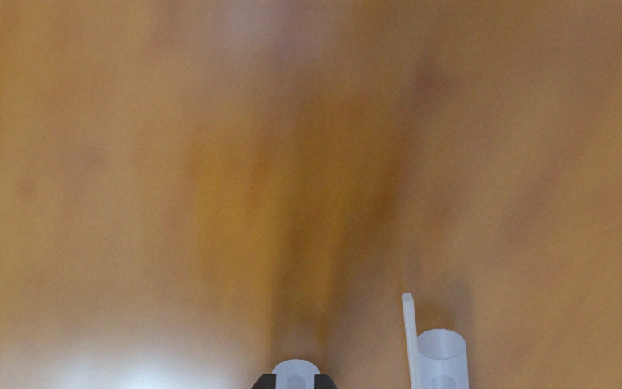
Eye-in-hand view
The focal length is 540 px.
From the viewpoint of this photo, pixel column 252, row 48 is 3.6in away.
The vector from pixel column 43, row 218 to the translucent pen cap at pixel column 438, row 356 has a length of 3.4in.
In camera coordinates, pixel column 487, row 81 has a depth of 3.7in.
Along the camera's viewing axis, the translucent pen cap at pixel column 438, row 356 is 4.5in out.
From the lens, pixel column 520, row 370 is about 4.6in away.
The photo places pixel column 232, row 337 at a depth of 4.4in.
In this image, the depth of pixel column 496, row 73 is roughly 3.7in.
